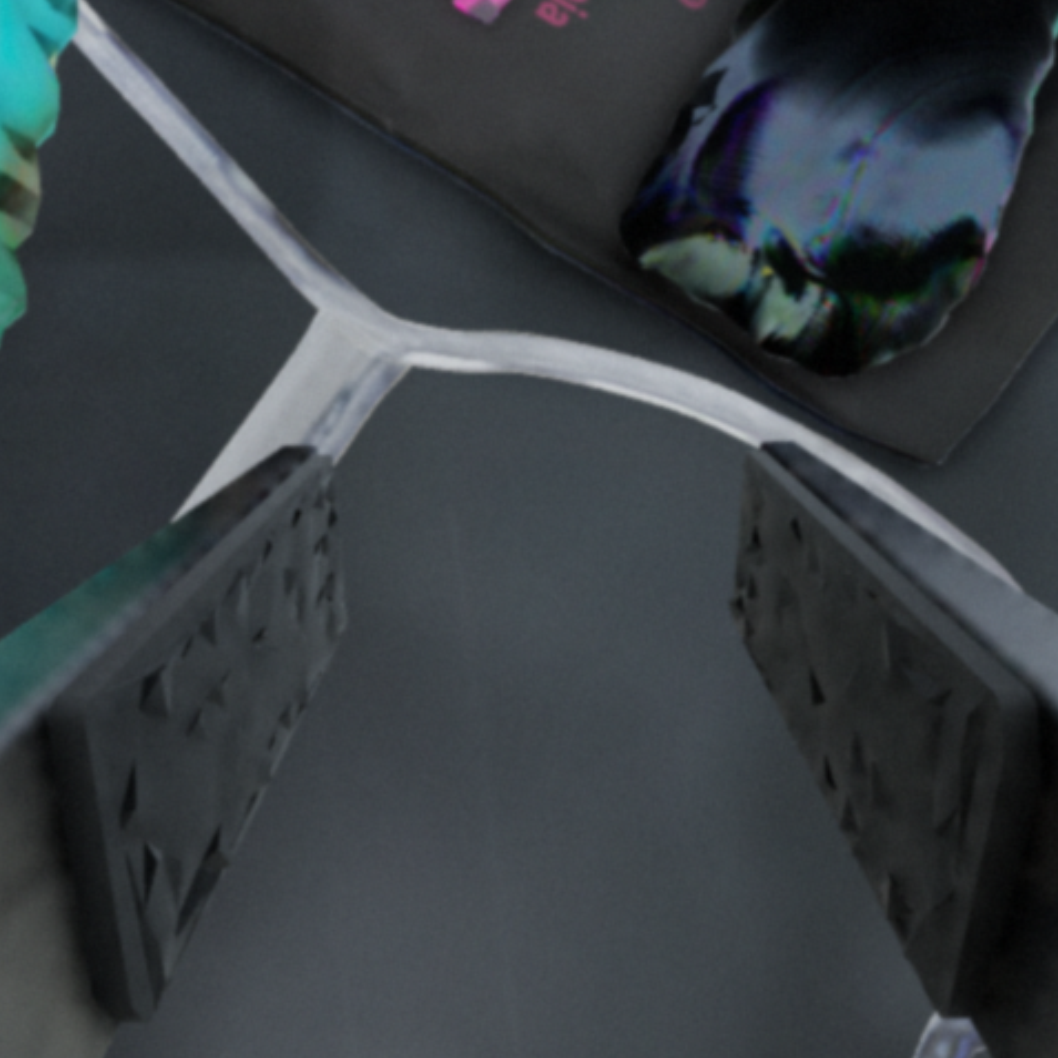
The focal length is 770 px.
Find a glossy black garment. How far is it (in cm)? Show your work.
Location: (835, 267)
Endpoints: (736, 19), (1013, 183)
Size in the image = sqrt((1013 - 736)**2 + (183 - 19)**2) = 322 px
Actual size ~ 11.6 cm
Distance = focal length * actual size / size in the image = 770 * 11.6 / 322 = 27.7 cm
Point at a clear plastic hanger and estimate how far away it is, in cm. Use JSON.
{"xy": [340, 389], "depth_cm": 27.7}
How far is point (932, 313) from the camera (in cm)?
26.3
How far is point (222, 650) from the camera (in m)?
0.06
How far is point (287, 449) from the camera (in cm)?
8.8
